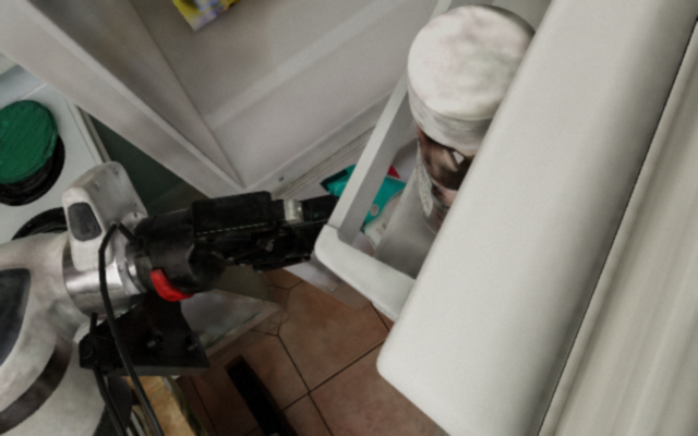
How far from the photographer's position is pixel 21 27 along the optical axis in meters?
0.32

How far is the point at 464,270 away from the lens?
0.449 ft

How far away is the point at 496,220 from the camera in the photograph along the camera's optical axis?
0.455 ft

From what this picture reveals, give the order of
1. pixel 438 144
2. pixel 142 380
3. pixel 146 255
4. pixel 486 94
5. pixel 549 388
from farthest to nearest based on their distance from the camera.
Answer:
1. pixel 142 380
2. pixel 146 255
3. pixel 438 144
4. pixel 486 94
5. pixel 549 388

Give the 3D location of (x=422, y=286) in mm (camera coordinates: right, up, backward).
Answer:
(22, -20, -140)

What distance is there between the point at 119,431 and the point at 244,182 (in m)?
0.42

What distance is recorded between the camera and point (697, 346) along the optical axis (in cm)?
8.7

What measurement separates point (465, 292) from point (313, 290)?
1640mm

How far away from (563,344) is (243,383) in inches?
64.95

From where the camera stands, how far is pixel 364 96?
670 millimetres

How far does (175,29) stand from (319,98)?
27.0 centimetres

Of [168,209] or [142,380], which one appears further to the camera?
[168,209]

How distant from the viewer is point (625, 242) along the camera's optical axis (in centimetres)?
9.4

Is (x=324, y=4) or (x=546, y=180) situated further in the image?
(x=324, y=4)

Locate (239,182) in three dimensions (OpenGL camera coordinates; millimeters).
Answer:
(-150, 48, -647)

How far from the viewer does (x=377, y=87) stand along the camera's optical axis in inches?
26.41

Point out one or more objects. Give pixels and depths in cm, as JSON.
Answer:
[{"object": "burner", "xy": [37, 176], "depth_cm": 100.9}]

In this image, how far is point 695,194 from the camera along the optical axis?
0.311 ft
